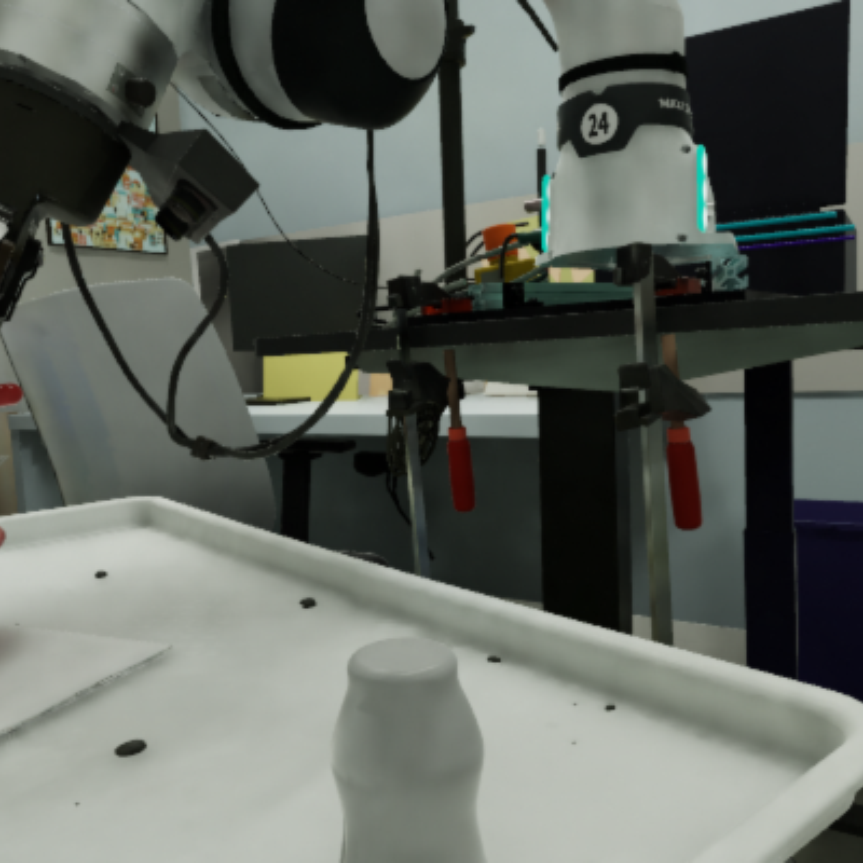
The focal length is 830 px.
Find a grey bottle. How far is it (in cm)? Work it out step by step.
Position in the image: (415, 782)
Opposite edges: (330, 752), (485, 748)
Apparent span = sqrt((485 - 330)^2 + (752 - 748)^2) = 155 px
Actual span: about 3.9 cm
Distance = focal length * actual span / apparent span = 830 * 3.9 / 155 = 20.9 cm
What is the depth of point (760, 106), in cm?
113.4
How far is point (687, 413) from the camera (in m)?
0.60
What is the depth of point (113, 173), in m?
0.42
